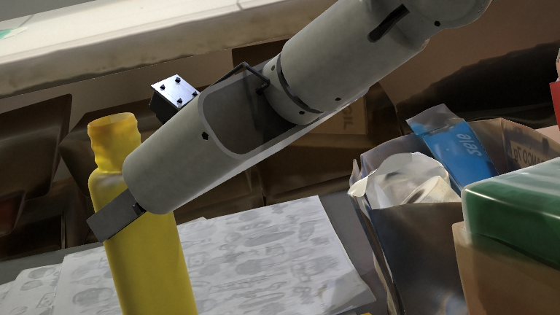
(1) Which is the far one, the spot at pixel <461, 121> or the spot at pixel <364, 54>?
Solution: the spot at pixel <461, 121>
(2) Need depth of the spot at pixel <358, 299> from the camera. (in cm) Round it. Spell it out.
Solution: ninety-nine centimetres
(3) Which is farther out, the spot at pixel <451, 294> or the spot at pixel <82, 276>?
Solution: the spot at pixel <82, 276>
(4) For this image, determine the depth of the spot at pixel <271, 263>. (in cm) Round it. Spell it out.
Solution: one hundred seventeen centimetres
